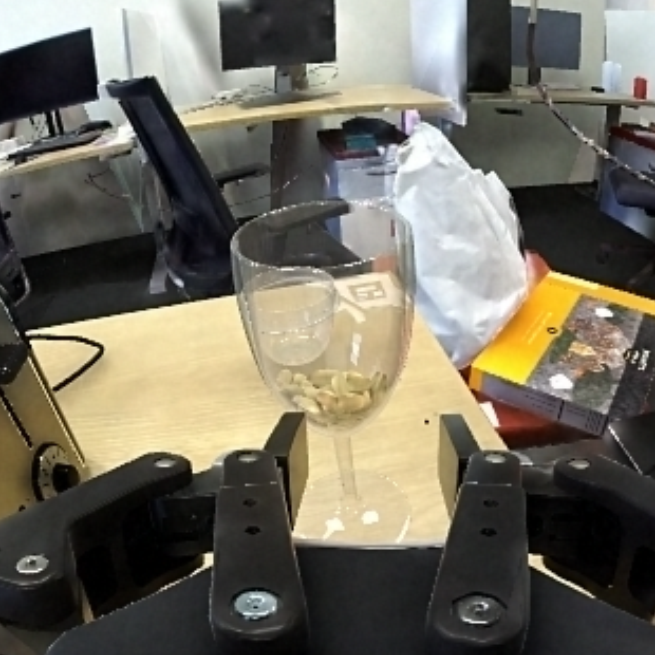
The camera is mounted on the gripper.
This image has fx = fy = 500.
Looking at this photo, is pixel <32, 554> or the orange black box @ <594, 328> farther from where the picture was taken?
The orange black box @ <594, 328>, I'd say.
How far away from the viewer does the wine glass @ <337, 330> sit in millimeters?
It's roughly 193 millimetres from the lens.
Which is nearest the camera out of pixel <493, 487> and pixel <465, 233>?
Should be pixel <493, 487>.
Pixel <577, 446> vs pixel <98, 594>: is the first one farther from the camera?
Yes.
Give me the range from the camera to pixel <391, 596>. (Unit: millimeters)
Roughly 63 millimetres from the viewpoint.
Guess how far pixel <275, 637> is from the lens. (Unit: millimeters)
That's 47 millimetres.
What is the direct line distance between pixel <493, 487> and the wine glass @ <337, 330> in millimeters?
Around 119 millimetres, point to point.
